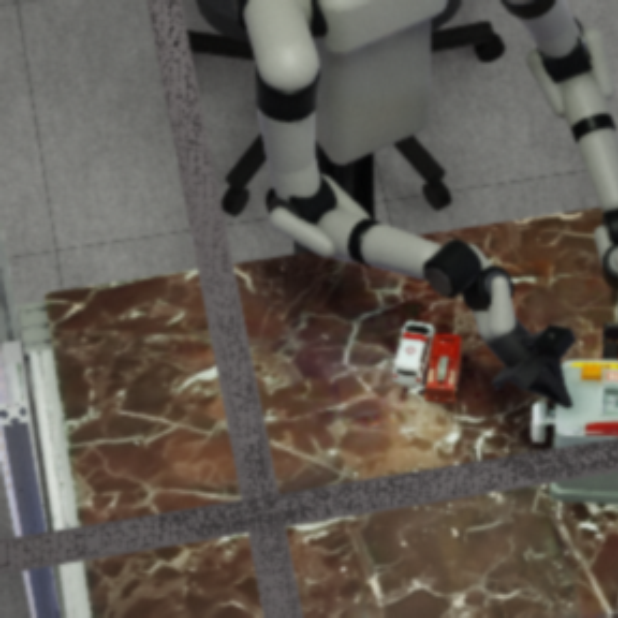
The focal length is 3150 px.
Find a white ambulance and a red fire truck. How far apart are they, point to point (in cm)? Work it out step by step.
White ambulance: at (410, 372), depth: about 455.9 cm
Red fire truck: at (438, 378), depth: about 453.2 cm
Gap across the image: about 4.2 cm
Depth gap = 455.9 - 453.2 = 2.7 cm
Total distance = sqrt(gap across the image^2 + depth gap^2) = sqrt(4.2^2 + 2.7^2) = 5.0 cm
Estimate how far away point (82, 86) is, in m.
5.874
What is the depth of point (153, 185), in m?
5.742
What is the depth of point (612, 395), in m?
4.415
